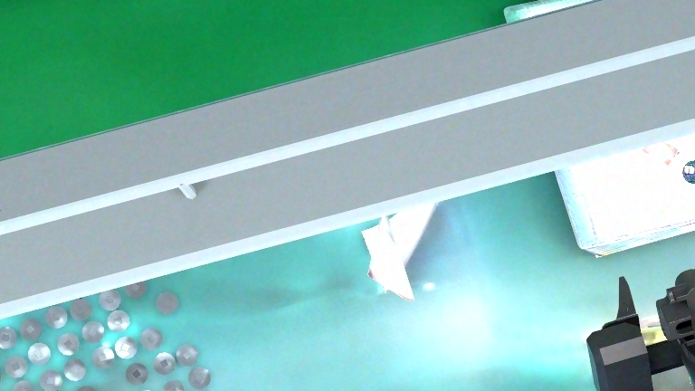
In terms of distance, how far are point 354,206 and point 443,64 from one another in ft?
0.296

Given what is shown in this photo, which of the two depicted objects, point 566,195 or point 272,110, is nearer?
point 272,110

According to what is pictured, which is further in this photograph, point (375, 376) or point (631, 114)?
point (375, 376)

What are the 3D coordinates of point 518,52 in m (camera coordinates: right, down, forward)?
(0.069, -0.058, 0.852)

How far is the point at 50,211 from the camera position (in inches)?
33.45

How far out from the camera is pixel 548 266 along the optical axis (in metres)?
1.910

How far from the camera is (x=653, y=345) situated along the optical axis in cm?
157.7

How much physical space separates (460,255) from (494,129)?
1.004 meters

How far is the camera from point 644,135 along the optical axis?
91.4 cm

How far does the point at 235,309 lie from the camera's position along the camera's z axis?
75.28 inches

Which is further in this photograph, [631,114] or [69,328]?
[69,328]

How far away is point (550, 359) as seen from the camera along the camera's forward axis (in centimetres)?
190.0

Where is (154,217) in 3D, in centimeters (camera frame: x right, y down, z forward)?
(-8.4, 1.0, 91.2)

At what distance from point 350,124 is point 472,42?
0.060 metres

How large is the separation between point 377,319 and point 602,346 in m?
0.392

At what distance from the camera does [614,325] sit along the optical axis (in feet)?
5.149

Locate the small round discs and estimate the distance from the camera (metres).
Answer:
(116, 319), 1.909 metres

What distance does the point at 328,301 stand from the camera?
191.1 cm
